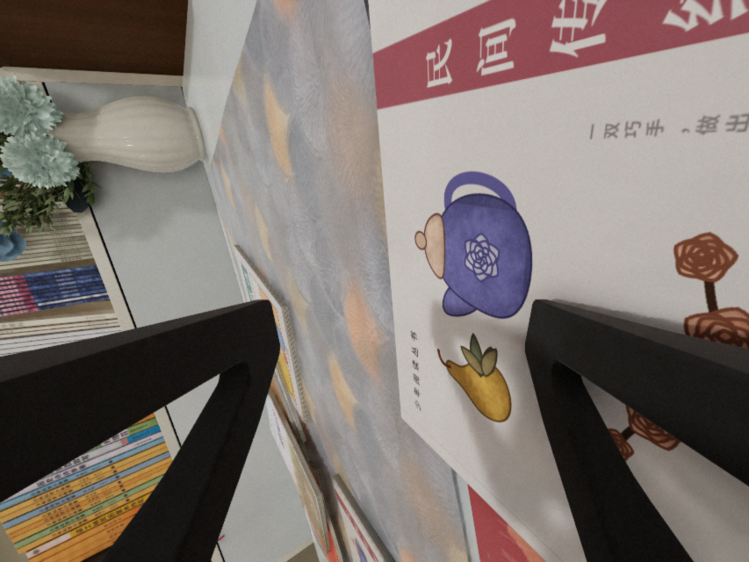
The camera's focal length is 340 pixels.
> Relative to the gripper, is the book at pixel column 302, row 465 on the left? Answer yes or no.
Yes
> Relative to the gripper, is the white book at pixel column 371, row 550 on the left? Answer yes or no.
Yes
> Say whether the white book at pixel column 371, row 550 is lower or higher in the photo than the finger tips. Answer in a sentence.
The white book at pixel column 371, row 550 is lower in the photo.
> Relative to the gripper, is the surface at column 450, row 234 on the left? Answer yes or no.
No
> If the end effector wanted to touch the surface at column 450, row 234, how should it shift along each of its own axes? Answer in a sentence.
Measured from the fingertips in the tool frame, the surface at column 450, row 234 lies 1.4cm to the right, 1.1cm up and 3.2cm forward.
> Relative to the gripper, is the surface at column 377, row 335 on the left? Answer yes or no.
Yes
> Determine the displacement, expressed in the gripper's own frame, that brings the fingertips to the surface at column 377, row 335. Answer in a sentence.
Measured from the fingertips in the gripper's own frame, the surface at column 377, row 335 lies 1.7cm to the left, 6.6cm down and 8.7cm forward.
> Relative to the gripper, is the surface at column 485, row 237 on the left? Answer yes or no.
No
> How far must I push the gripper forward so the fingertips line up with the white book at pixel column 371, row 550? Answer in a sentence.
The white book at pixel column 371, row 550 lies ahead of the gripper tips, along the gripper axis, by 9.3cm.
